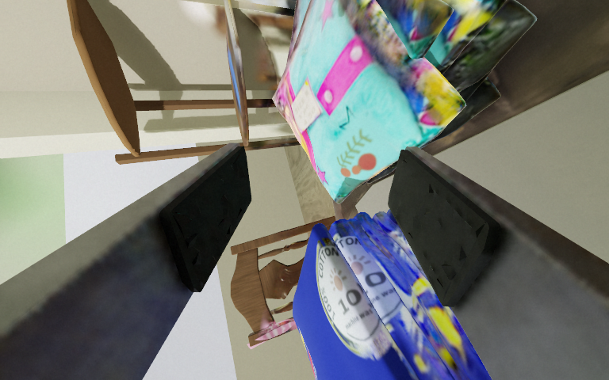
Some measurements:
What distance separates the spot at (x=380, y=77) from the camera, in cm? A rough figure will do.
16 centimeters from the camera.
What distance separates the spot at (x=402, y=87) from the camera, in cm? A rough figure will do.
15 centimeters from the camera.
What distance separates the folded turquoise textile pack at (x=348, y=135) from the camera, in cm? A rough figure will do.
20 centimeters from the camera.
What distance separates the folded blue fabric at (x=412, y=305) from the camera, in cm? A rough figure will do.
15 centimeters from the camera.
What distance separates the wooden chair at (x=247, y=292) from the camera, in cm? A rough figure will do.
85 centimeters from the camera.
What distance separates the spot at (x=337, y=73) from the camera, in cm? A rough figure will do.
18 centimeters from the camera.
